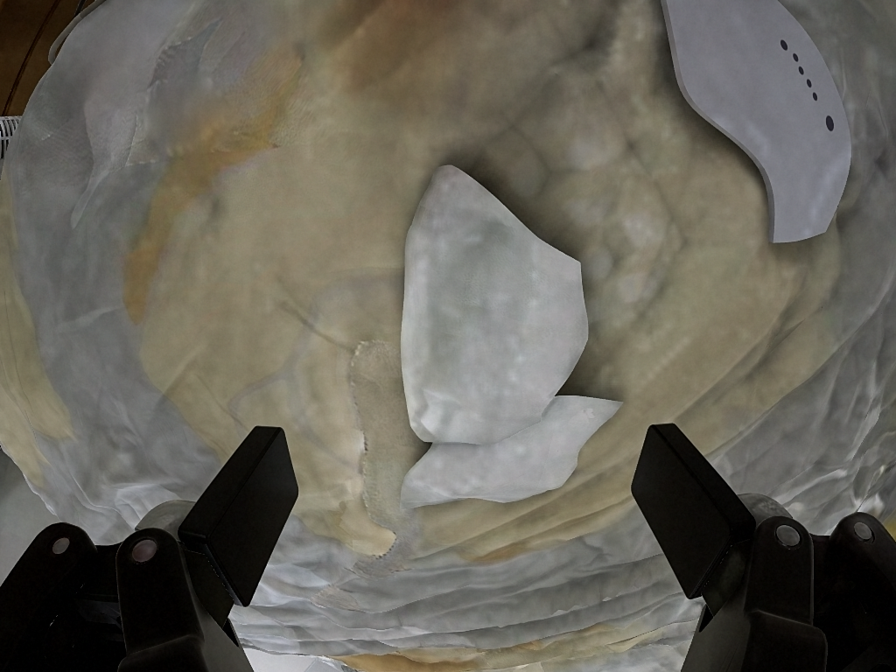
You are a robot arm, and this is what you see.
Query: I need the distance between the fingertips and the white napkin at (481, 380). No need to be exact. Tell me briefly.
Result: Around 6 cm to the white napkin.
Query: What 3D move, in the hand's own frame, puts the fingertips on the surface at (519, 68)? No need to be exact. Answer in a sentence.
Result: Go 2 cm to the right, 11 cm up and 7 cm forward.
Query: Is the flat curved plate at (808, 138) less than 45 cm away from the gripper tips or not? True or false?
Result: true
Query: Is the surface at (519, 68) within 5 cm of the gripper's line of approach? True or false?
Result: false
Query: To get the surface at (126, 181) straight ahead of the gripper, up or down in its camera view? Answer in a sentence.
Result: Move the hand up.
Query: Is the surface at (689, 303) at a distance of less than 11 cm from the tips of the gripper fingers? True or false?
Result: false
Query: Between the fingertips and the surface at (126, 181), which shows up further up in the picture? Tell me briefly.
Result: The surface at (126, 181) is further up in the picture.
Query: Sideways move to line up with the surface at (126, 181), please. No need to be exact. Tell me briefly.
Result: 18 cm to the left or so.
